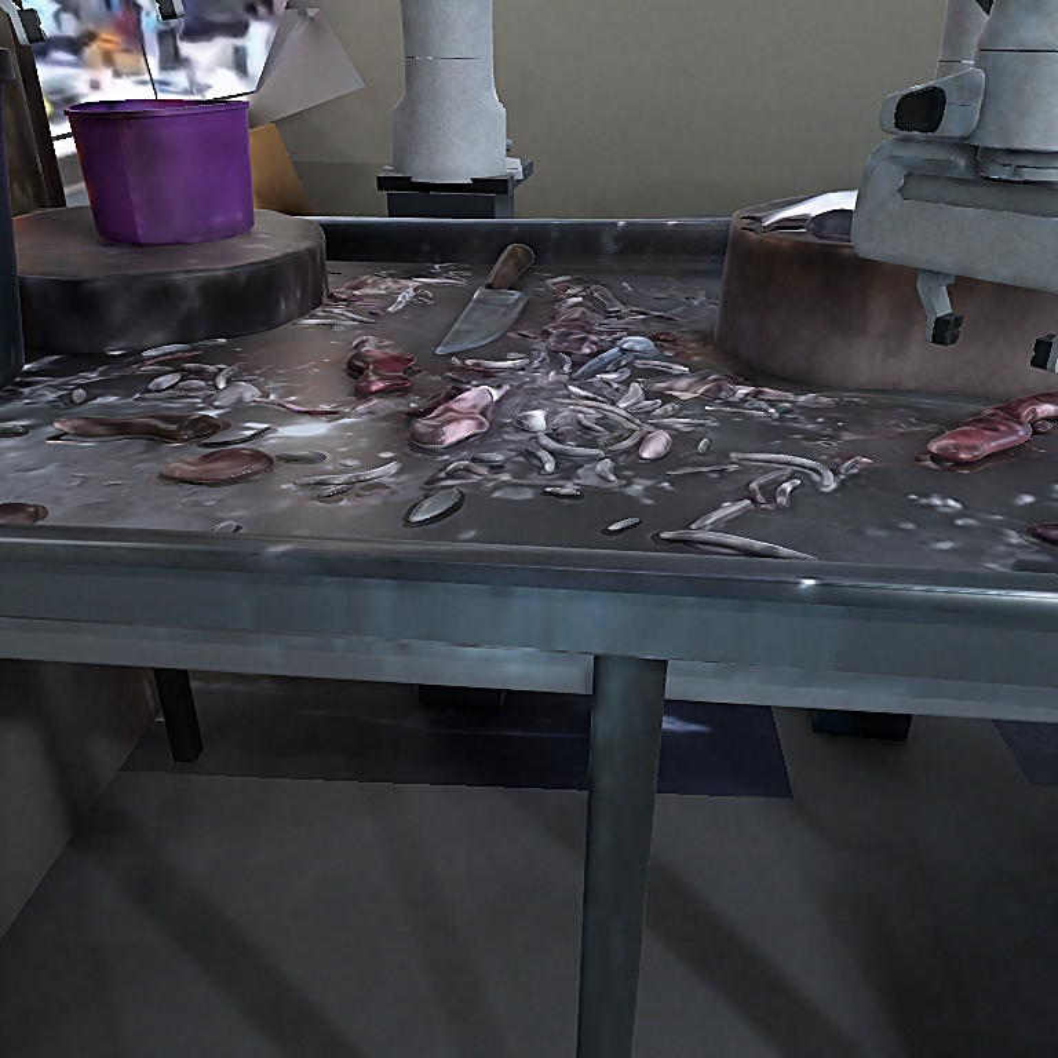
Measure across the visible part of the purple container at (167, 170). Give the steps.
True size ≈ 14.7 cm
Endpoints: (82, 174), (250, 168)
Size in pixels = sqrt((250 - 82)^2 + (174 - 168)^2) = 168 px
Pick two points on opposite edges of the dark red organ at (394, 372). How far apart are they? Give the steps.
True size ≈ 5.7 cm
Endpoints: (348, 376), (421, 370)
Size in pixels = sqrt((421 - 348)^2 + (376 - 370)^2) = 73 px
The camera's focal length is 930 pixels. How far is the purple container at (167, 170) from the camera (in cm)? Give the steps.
Distance from the camera = focal length * true size / size in pixels = 930 * 14.7 / 168 = 81.4 cm
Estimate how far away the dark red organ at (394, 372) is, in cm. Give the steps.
Distance from the camera = focal length * true size / size in pixels = 930 * 5.7 / 73 = 72.6 cm
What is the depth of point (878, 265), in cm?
66.5
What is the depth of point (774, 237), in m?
0.706
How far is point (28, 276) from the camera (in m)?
0.755
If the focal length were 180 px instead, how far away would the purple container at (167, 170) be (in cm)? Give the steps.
Distance from the camera = focal length * true size / size in pixels = 180 * 14.7 / 168 = 15.8 cm
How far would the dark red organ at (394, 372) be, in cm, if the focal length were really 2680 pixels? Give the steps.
Distance from the camera = focal length * true size / size in pixels = 2680 * 5.7 / 73 = 209.3 cm
